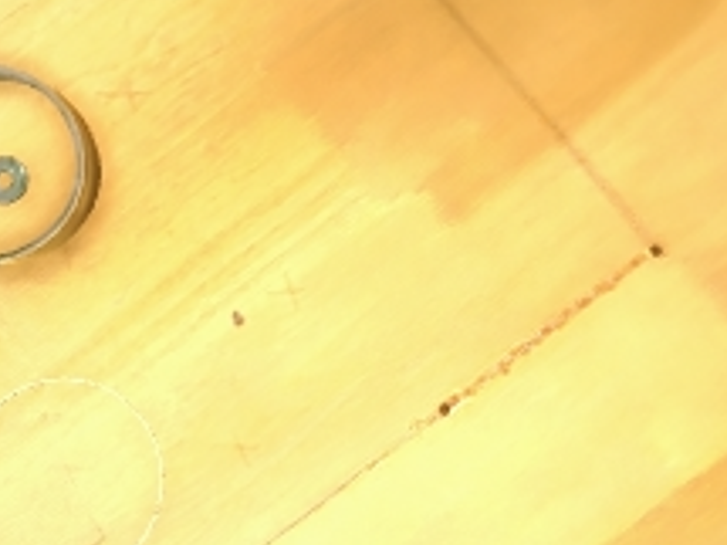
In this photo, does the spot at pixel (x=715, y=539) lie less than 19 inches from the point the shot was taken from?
no
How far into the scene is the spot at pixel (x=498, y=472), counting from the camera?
approximately 34.1 inches
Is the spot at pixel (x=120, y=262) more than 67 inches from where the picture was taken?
no
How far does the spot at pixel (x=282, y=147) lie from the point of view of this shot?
approximately 34.7 inches
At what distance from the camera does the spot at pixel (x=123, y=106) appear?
approximately 34.8 inches
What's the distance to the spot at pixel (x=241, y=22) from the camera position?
approximately 34.9 inches
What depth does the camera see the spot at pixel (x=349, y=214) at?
approximately 34.6 inches
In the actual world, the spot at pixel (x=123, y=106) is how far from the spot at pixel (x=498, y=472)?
approximately 8.1 inches
